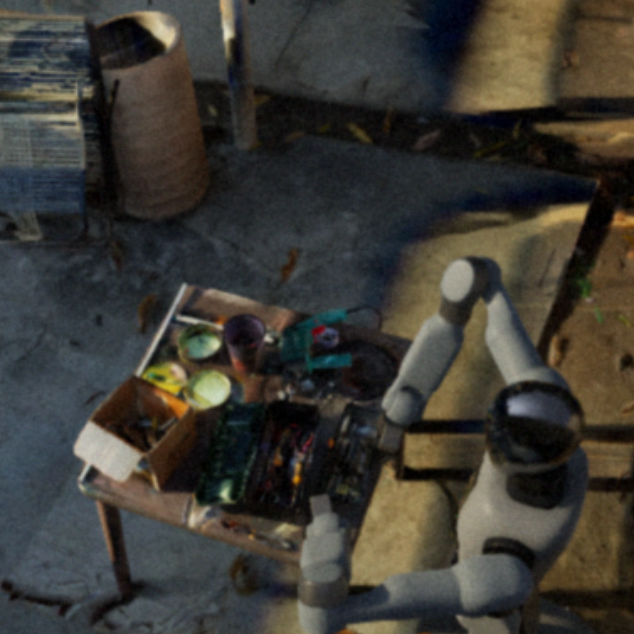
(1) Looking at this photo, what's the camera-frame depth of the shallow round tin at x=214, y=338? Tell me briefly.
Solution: It's 2.97 m away.
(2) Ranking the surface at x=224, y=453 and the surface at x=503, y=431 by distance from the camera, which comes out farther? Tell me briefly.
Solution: The farther one is the surface at x=224, y=453.
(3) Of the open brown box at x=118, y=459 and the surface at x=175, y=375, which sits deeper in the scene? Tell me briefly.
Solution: I think the surface at x=175, y=375.
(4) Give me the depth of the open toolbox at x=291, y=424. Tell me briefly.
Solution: Maybe 2.76 m.
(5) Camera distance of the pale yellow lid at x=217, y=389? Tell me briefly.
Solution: Looks like 2.85 m.
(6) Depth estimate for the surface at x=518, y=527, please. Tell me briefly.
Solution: 1.95 m, roughly.
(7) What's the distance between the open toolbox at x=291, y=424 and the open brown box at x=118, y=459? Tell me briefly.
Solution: Straight line: 0.50 m.
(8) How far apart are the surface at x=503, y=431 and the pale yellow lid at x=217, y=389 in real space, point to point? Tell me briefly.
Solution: It comes to 1.19 m.
